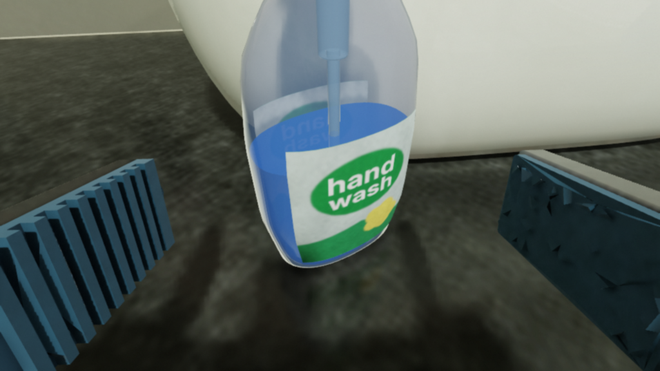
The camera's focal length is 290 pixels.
which direction should the robot hand go, and how much, to face the clear soap bottle straight on
=> Move 0.9 centimetres to the left and 2.7 centimetres up.
Q: fingertip offset to the point at (624, 33) in gripper frame?
=> Looks like 12.5 centimetres to the right, 4.5 centimetres up and 6.8 centimetres forward.
From the wrist camera, does the point at (595, 27) show up left or right of the gripper?
=> It's right for the point at (595, 27).
In the wrist view, how should the gripper be shifted to sit in line with the point at (341, 315)?
=> 0.5 centimetres to the right and 6.5 centimetres down should do it.
image from the wrist: is it up or down to get on the point at (595, 27)
=> Looks like up.
